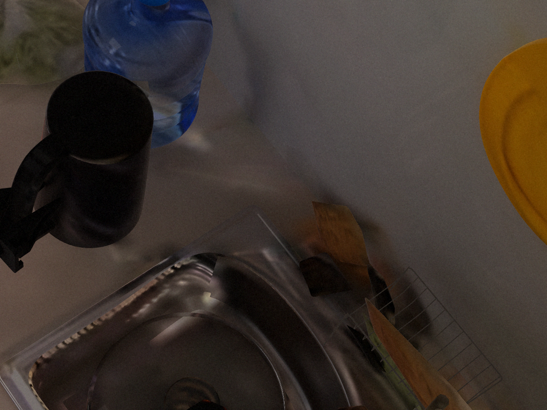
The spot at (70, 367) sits 1.50 m from the camera.
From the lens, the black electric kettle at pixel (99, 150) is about 1.21 m away.
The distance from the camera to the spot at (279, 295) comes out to 1.49 m.
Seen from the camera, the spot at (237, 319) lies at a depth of 1.61 m.
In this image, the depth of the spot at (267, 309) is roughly 1.55 m.
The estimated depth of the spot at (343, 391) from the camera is 1.45 m.
